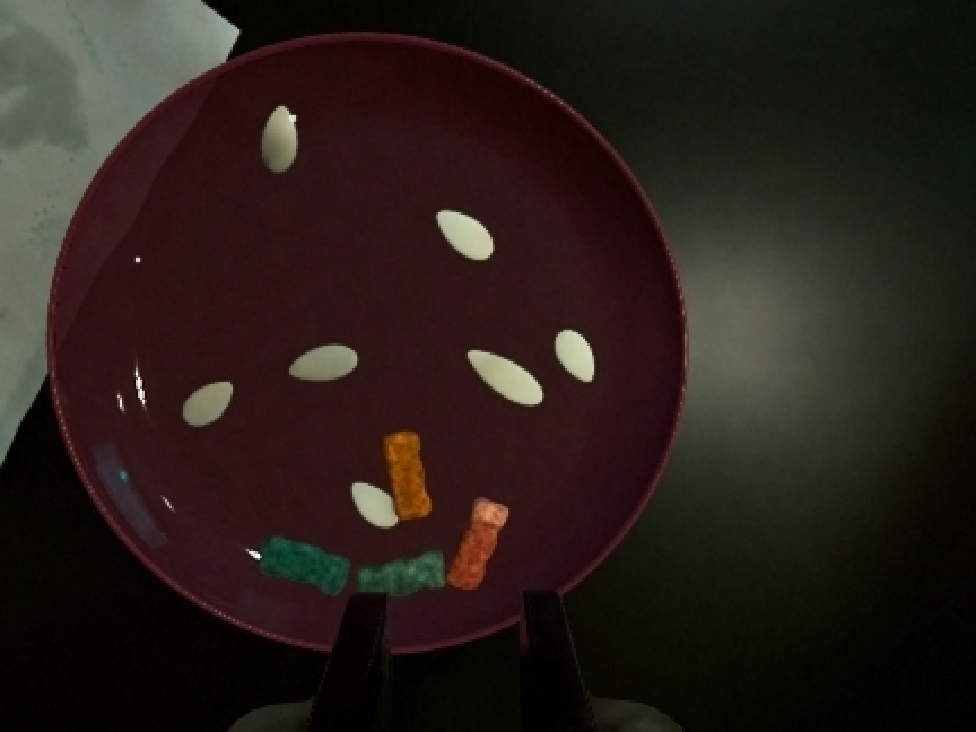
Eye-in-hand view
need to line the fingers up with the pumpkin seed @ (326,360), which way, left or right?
left
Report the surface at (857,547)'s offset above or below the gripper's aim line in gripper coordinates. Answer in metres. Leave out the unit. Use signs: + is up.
-0.039
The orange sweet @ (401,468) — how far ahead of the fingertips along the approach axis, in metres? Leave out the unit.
0.098
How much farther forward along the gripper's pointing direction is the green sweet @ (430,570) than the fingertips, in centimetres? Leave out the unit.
9.7
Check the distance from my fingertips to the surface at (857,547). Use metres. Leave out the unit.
0.186
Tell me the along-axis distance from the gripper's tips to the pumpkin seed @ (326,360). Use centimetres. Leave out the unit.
10.1
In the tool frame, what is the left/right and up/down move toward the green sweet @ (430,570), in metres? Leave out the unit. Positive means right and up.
[-0.009, -0.039]
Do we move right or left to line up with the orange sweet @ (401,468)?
left
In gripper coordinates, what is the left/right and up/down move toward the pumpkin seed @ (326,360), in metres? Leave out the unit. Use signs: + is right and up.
[-0.041, 0.031]
